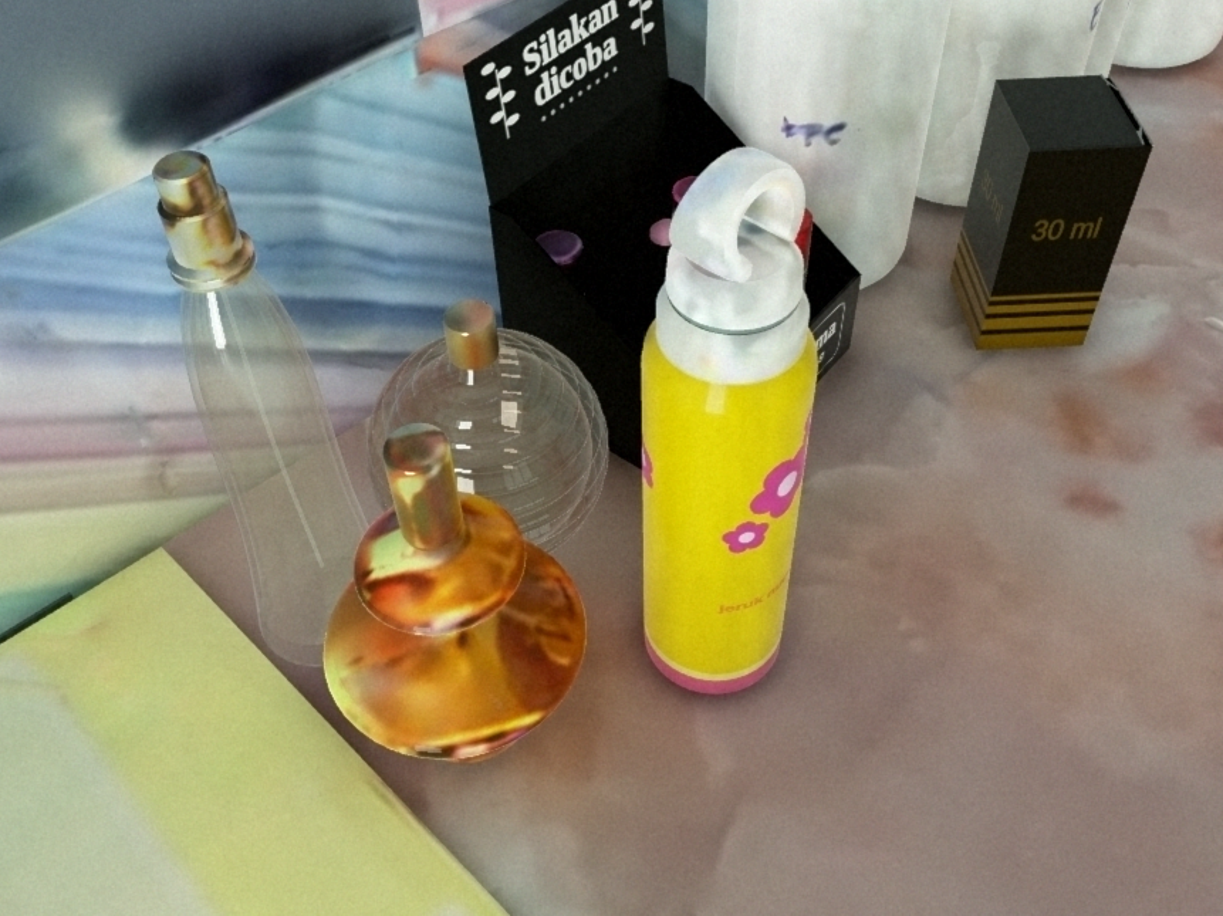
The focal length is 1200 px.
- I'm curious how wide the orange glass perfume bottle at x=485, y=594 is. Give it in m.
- Approximately 0.078 m.
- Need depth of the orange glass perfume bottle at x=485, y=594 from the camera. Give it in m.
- Approximately 0.329 m.
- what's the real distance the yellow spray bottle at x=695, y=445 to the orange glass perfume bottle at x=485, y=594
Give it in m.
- Approximately 0.072 m.
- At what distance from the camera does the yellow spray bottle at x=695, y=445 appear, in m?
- Approximately 0.314 m.
